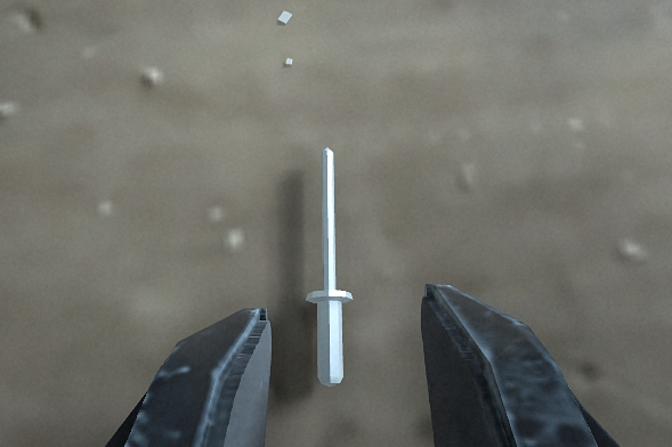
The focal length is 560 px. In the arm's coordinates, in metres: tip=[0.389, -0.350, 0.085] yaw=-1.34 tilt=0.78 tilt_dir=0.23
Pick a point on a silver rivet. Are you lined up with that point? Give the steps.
Silver rivet: pixel (326, 308)
Going straight down, the gripper lands at: (342, 323)
Error right in the image ≈ -0.003 m
Error up in the image ≈ 0.002 m
Image right, in the arm's axes = (cos(yaw), sin(yaw)) = (cos(-1.34), sin(-1.34)) = (0.229, -0.973)
Image up, in the arm's axes = (-sin(yaw), cos(yaw)) = (0.973, 0.229)
Move = error right × image right + error up × image up = -0.003 × (0.229, -0.973) + 0.002 × (0.973, 0.229) = (0.001, 0.003) m
Goal = tip + move = (0.389, -0.350) + (0.001, 0.003) = (0.390, -0.347) m
Length of the move = √(0.001² + 0.003²) = 0.003 m
Lined up (within 0.02 m)? 0.003 < 0.02, so yes
